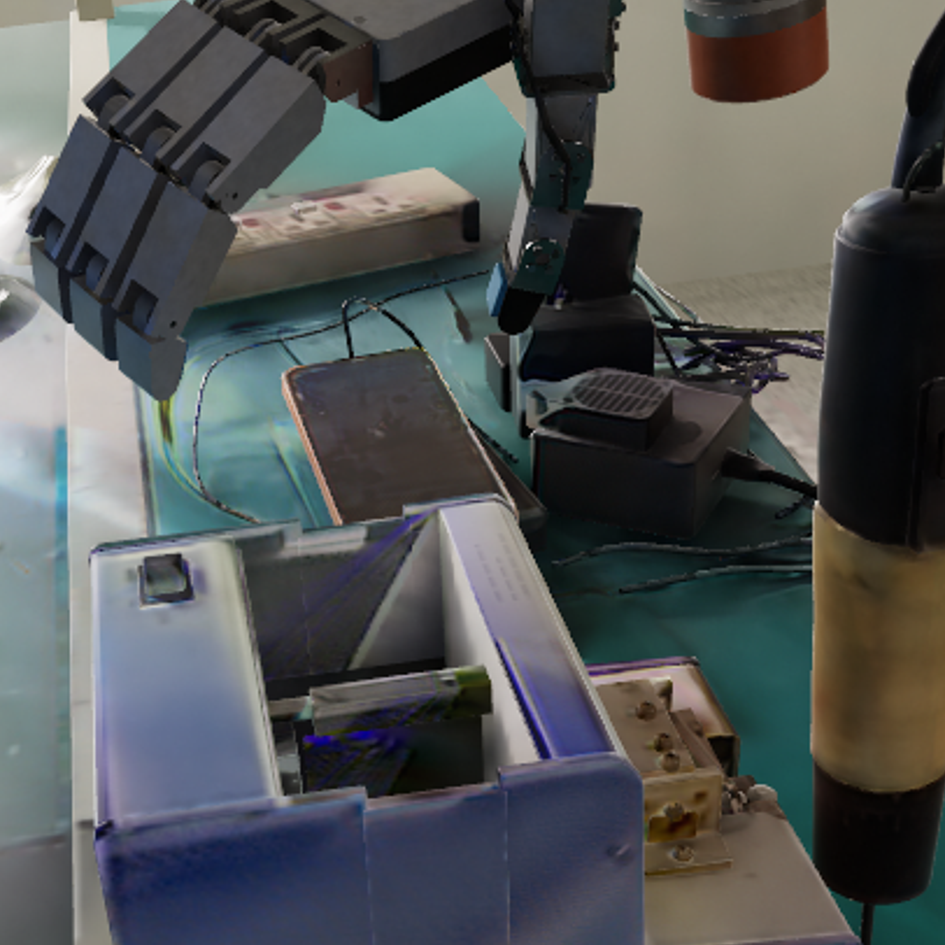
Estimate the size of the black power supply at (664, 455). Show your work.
Physical size ≈ 10.9 cm
Opposite edges: (531, 438), (772, 470)
Size in the image = √((772 − 531)² + (470 − 438)²) = 243 px
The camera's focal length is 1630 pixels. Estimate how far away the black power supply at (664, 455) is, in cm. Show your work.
Distance = focal length × physical size / size in the image = 1630 × 10.9 / 243 = 73.1 cm
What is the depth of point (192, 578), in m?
0.449
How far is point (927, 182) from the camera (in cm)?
38.9
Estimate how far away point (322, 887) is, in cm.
37.8
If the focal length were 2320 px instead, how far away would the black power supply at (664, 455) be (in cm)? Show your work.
Distance = focal length × physical size / size in the image = 2320 × 10.9 / 243 = 104.1 cm
